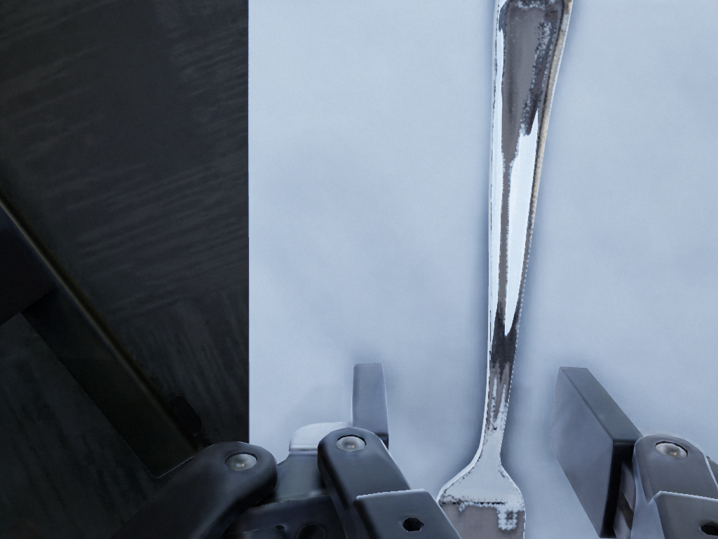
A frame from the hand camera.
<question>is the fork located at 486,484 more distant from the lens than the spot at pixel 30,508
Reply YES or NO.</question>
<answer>NO</answer>
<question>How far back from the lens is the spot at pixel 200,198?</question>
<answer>80.1 cm</answer>
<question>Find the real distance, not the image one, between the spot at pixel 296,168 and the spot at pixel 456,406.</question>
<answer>7.5 cm</answer>
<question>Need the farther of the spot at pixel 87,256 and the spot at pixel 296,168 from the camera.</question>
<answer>The spot at pixel 87,256</answer>
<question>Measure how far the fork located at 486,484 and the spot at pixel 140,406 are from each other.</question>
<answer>67.5 cm</answer>
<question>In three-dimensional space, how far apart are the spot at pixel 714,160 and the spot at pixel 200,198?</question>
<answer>69.3 cm</answer>
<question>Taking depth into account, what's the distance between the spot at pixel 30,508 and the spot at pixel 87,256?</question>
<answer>36.5 cm</answer>
